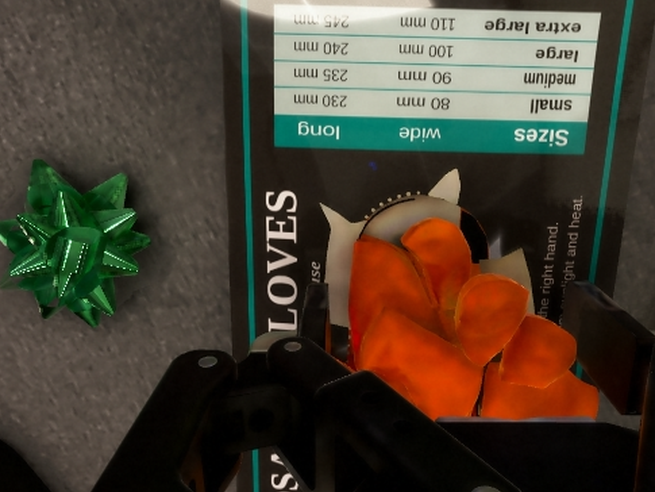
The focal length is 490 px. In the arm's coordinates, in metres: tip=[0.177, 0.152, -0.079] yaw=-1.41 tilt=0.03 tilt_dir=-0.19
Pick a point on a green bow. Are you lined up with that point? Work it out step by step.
Green bow: at (57, 242)
Going straight down, the gripper lands at: (435, 284)
Offset right in the image ≈ -0.148 m
Offset up in the image ≈ 0.012 m
Image right, in the arm's axes = (cos(yaw), sin(yaw)) = (cos(-1.41), sin(-1.41)) = (0.160, -0.987)
Image up, in the arm's axes = (-sin(yaw), cos(yaw)) = (0.987, 0.160)
Move = offset right · image right + offset up · image up = -0.148 · (0.160, -0.987) + 0.012 · (0.987, 0.160) = (-0.012, 0.148) m
New position = tip + move = (0.177, 0.152) + (-0.012, 0.148) = (0.165, 0.300) m
Length of the move = √((-0.012)² + 0.148²) = 0.148 m
Lined up (within 0.02 m)? 0.148 ≥ 0.02, so no
